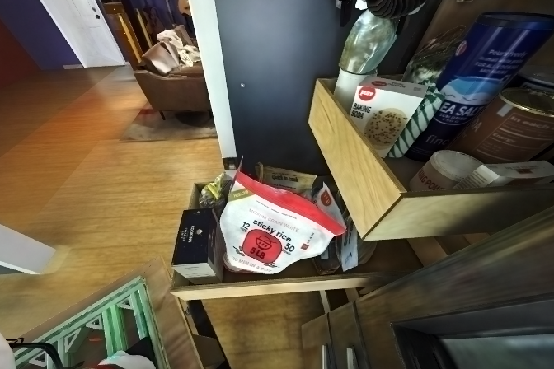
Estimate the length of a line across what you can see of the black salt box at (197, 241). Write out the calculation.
Real span ~ 20.0 cm
Endpoints: (196, 284), (199, 208)
Span in the image = sqrt((199 - 196)**2 + (284 - 208)**2) = 76 px
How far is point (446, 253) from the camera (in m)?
0.447
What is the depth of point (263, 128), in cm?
52.0
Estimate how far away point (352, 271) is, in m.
0.512
